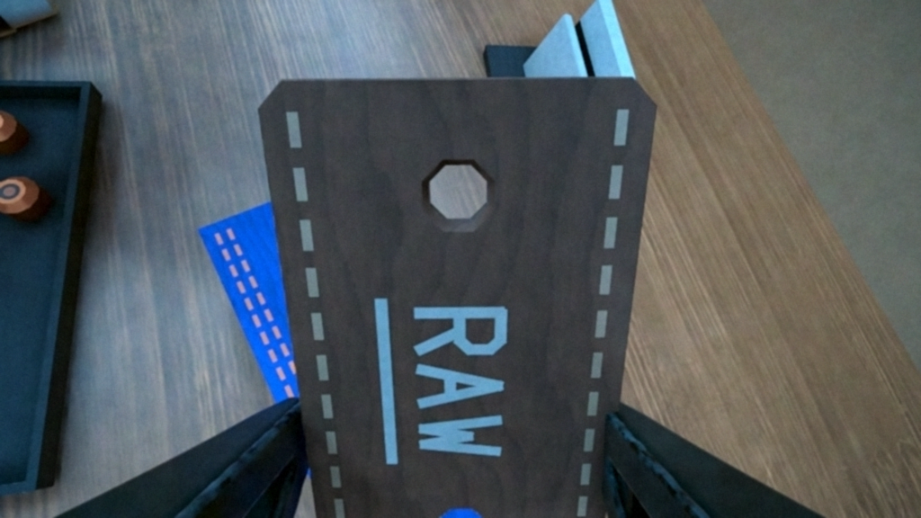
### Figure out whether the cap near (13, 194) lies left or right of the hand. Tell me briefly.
Left.

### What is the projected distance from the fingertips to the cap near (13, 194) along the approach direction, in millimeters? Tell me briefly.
About 150 mm, forward only.

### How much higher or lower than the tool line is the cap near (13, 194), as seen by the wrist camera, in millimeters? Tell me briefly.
It's 11 mm up.

